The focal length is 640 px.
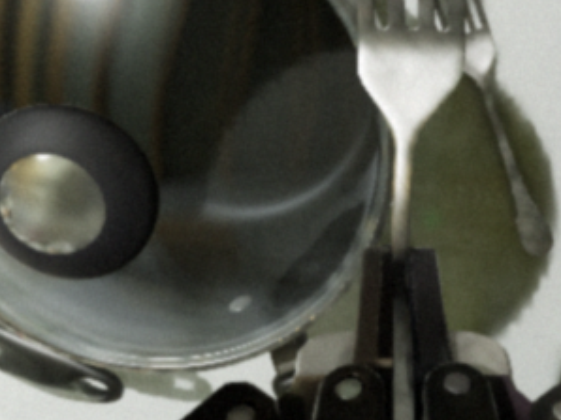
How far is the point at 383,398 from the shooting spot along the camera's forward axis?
0.112 metres

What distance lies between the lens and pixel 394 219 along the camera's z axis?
0.143 meters

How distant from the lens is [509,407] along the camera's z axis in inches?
4.43

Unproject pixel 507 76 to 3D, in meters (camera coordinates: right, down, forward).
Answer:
(0.120, -0.071, 0.321)

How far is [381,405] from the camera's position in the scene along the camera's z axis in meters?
0.110

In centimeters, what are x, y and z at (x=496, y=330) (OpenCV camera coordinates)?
(13.2, 7.3, 38.4)

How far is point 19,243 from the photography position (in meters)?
0.201

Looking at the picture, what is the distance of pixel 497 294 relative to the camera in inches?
14.71

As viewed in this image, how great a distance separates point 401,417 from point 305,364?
61mm

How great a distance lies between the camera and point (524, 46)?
313mm

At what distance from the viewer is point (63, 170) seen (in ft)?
0.616

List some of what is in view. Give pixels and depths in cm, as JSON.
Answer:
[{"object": "silver fork", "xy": [398, 72], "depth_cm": 14.0}, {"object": "glass lid", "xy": [29, 63], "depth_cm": 21.6}]
